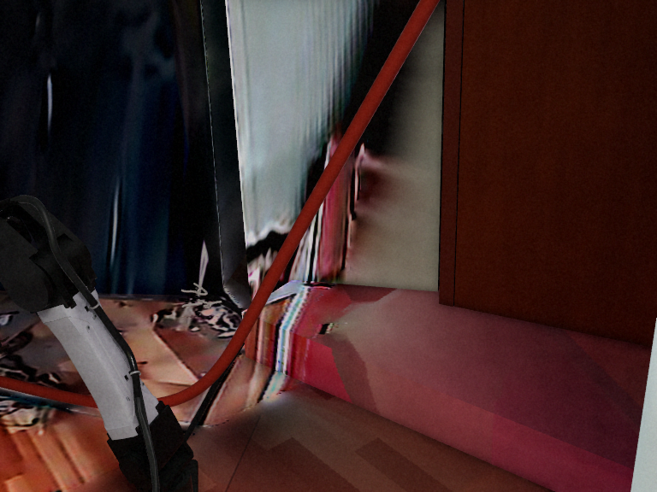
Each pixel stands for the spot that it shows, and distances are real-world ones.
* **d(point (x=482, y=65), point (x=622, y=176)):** 0.26 meters
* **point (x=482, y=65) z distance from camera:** 1.38 meters
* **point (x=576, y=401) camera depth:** 1.34 meters
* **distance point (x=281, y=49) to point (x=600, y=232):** 0.56 meters
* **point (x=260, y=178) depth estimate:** 1.60 meters
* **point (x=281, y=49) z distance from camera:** 1.49 meters
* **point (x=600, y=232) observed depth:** 1.41 meters
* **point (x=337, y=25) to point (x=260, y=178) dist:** 0.30 meters
